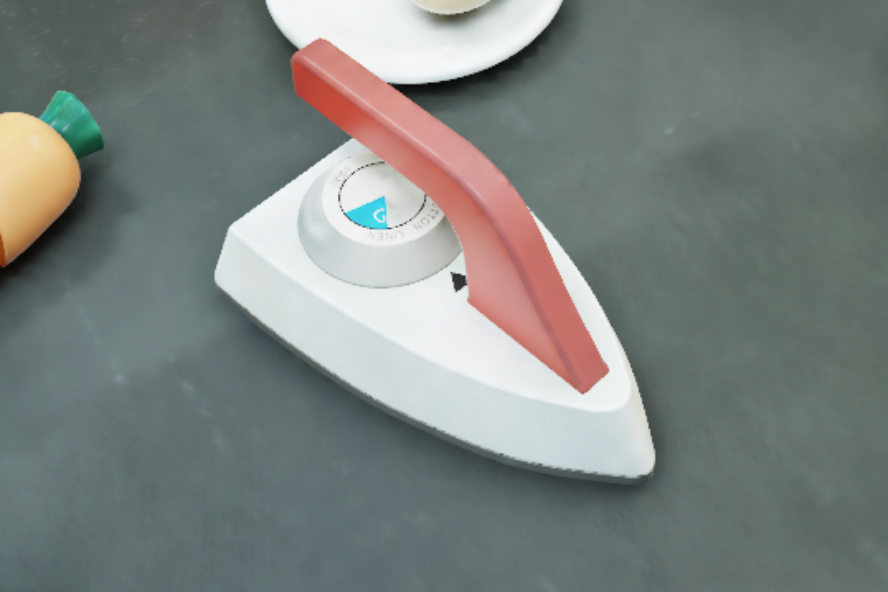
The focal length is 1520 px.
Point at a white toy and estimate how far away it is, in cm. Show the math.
Pixel: (449, 300)
Edge pixels: (290, 182), (651, 443)
Size in pixels = √((651 - 290)² + (443 - 182)²) = 445 px
True size ≈ 12.2 cm
Distance = focal length · true size / size in pixels = 1520 · 12.2 / 445 = 41.7 cm
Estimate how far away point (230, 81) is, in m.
0.482
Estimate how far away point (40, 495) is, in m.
0.389
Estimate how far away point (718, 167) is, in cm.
45.2
